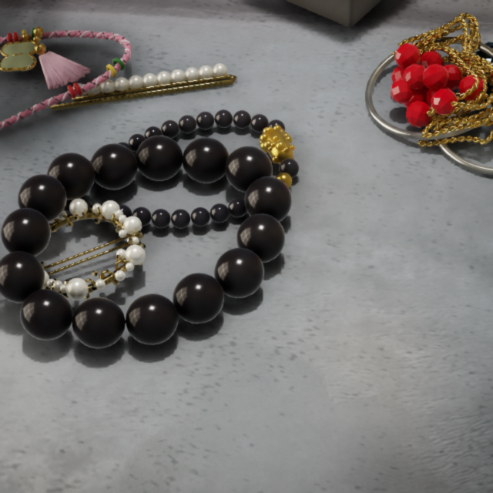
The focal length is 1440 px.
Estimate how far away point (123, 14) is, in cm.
55.0
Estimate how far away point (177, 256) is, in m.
0.461
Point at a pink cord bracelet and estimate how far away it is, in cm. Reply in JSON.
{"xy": [58, 64], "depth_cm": 52.0}
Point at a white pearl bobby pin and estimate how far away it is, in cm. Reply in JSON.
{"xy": [139, 82], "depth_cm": 51.4}
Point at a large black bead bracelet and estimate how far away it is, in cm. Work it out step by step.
Pixel: (155, 326)
Endpoints: (2, 241), (284, 241)
Size in the image = 284 - 2 = 282 px
Real size ≈ 8.7 cm
Distance = focal length · real size / size in the image = 1440 · 8.7 / 282 = 44.4 cm
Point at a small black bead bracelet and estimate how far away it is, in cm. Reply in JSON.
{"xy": [269, 140], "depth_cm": 48.4}
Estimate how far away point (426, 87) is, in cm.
49.8
